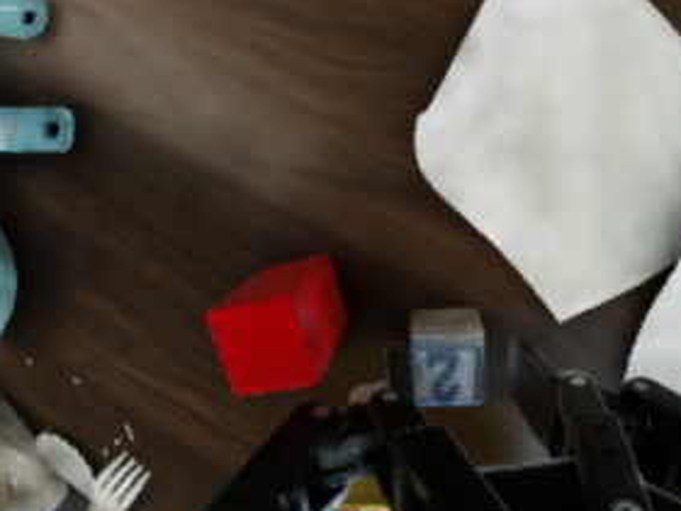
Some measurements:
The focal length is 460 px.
> Report the depth value at the point at column 531, row 32. [centimetres]
15.2
> Report the depth value at the napkin seen at column 599, row 156. [centimetres]
15.8
> Report the depth value at the wooden number cube seen at column 443, row 375. [centimetres]
15.9
> Report the depth value at the red block seen at column 278, row 339. [centimetres]
13.6
